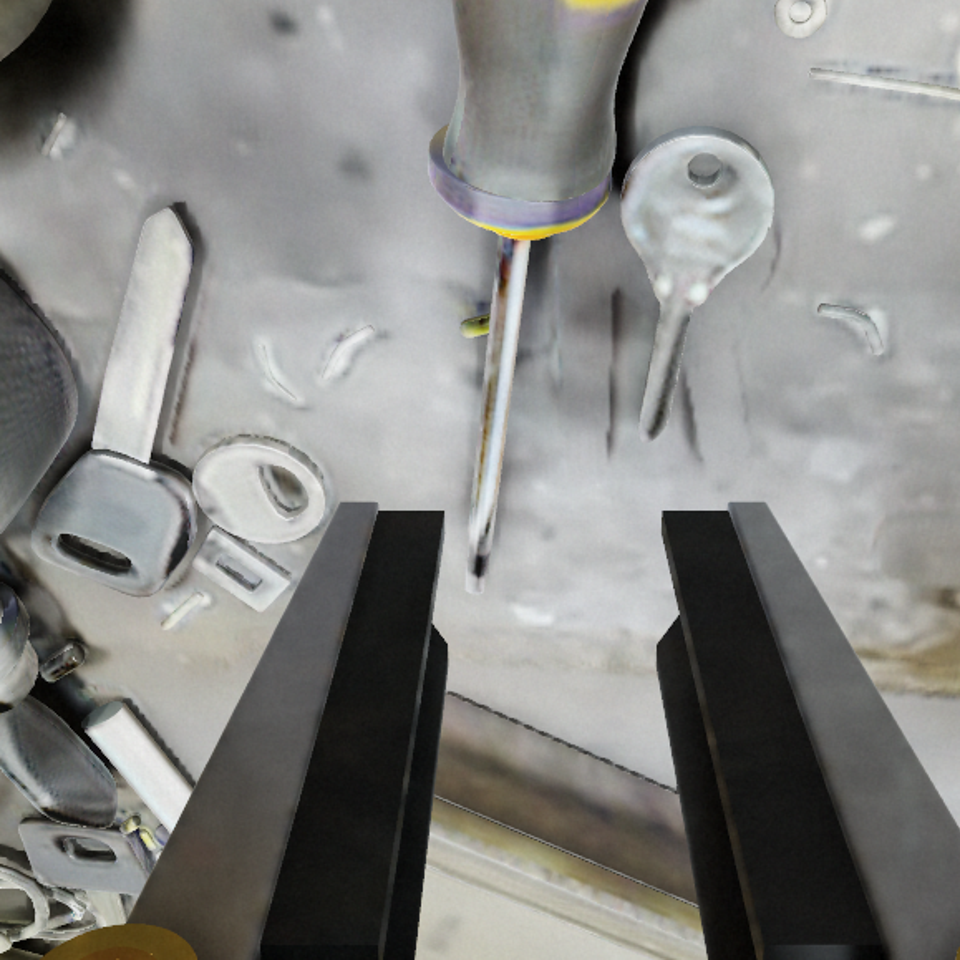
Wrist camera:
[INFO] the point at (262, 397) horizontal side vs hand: Left.
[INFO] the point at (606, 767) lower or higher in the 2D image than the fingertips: Lower.
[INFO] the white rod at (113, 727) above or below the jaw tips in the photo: Below.
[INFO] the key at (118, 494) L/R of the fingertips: Left.
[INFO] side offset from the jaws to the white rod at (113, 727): 3.5 inches to the left.
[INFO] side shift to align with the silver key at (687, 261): 0.8 inches to the right.
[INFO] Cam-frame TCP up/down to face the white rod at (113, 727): Down.
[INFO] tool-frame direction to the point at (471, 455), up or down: Down.
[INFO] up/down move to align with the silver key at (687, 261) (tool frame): 1.1 inches up.
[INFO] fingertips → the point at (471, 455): 2.9 inches.
